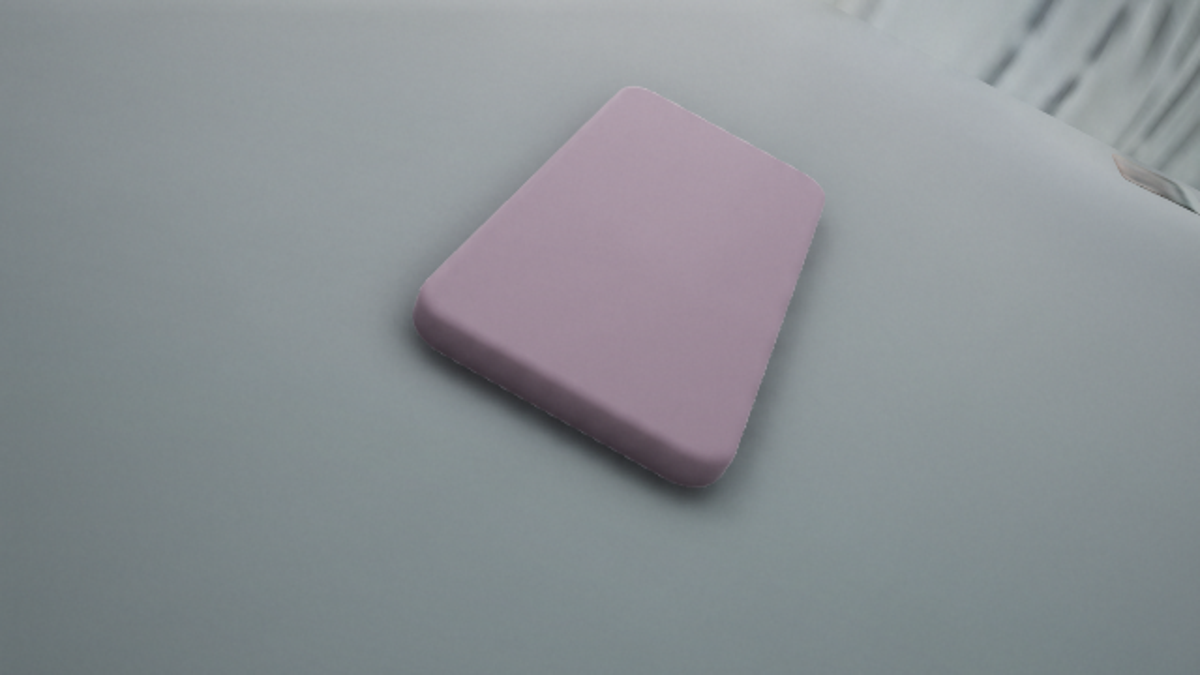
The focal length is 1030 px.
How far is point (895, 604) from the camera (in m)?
0.180
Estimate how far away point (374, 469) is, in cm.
15.8
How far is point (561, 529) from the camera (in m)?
0.163
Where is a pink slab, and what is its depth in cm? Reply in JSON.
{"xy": [660, 242], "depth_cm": 22.6}
